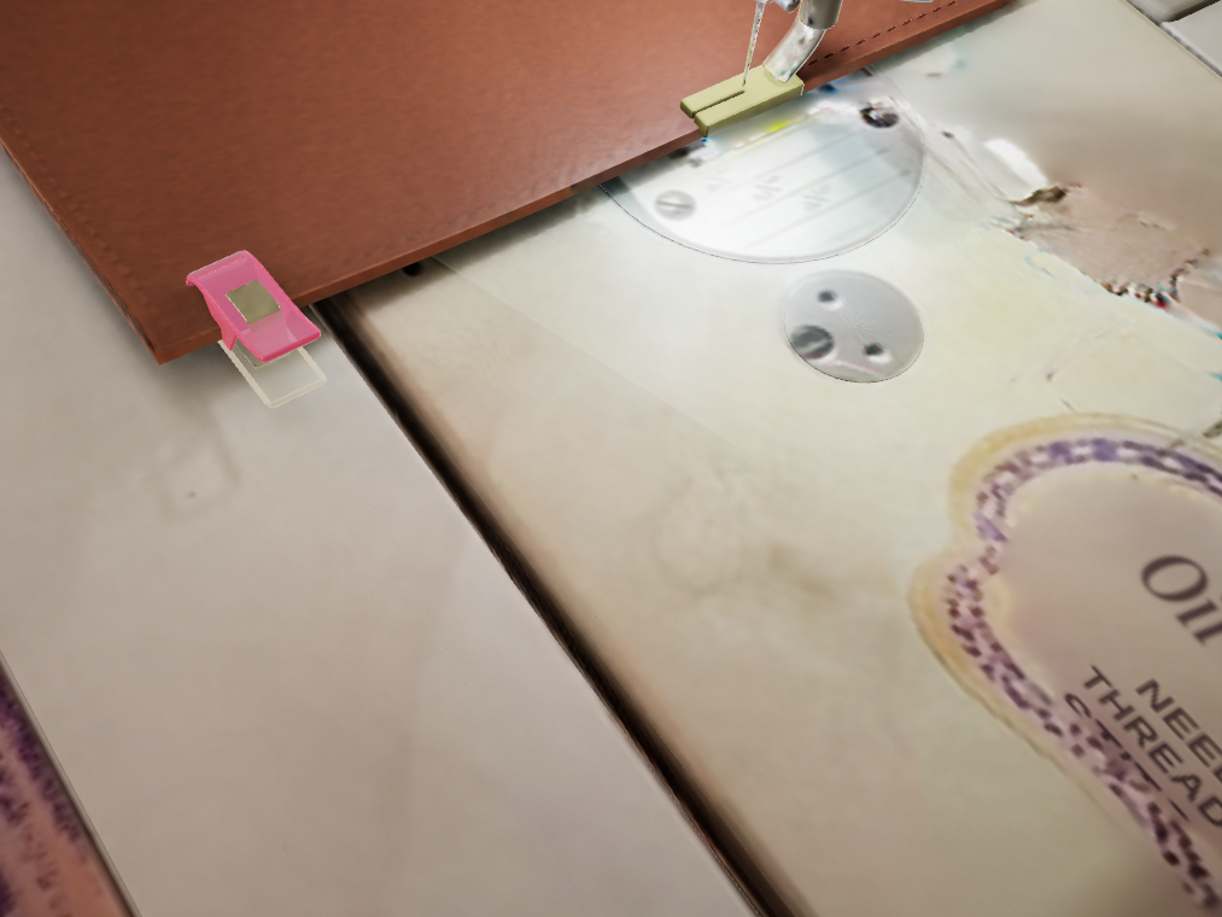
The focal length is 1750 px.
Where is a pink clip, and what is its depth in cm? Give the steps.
Location: (275, 369)
Opposite edges: (213, 263), (310, 390)
Size in the image = √((310 - 213)² + (390 - 263)²) = 160 px
Physical size ≈ 2.7 cm
Depth = focal length · physical size / size in the image = 1750 · 2.7 / 160 = 29.5 cm
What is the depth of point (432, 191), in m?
0.304
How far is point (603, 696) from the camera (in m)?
0.264
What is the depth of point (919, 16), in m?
0.338
